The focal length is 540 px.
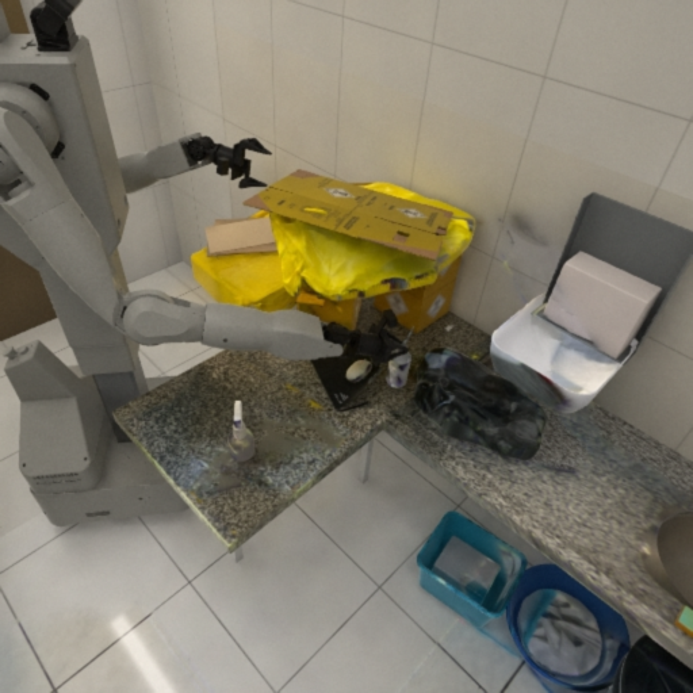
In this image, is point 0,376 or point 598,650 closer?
point 598,650

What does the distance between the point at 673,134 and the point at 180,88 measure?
6.517 ft

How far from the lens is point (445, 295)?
1717mm

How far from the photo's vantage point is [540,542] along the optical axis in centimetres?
121.8

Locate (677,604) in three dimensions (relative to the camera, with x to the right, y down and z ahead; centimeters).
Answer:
(70.0, 54.5, 114.3)

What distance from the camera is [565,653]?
65.46 inches

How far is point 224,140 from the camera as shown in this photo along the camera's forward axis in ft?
7.523

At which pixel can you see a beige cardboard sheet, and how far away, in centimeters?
[219, 242], 188.1 centimeters

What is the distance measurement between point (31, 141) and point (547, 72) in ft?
3.634

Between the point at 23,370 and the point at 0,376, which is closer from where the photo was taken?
the point at 23,370

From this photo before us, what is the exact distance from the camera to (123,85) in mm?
2419

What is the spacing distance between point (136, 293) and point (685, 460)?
4.707 feet

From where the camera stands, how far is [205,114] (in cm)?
230.7

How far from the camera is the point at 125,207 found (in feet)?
4.673

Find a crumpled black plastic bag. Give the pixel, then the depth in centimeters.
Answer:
(477,391), 145.9 centimeters

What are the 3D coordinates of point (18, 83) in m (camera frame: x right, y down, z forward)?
(-0.657, -0.527, 1.082)

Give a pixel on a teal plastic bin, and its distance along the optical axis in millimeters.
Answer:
[510,565], 1810 millimeters

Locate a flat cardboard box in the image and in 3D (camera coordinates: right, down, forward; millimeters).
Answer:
[330, 194], at (-42, -414, 1470)

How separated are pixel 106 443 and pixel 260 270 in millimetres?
807

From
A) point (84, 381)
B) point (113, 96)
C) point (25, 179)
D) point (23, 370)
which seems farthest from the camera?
point (113, 96)

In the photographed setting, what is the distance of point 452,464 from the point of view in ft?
4.436
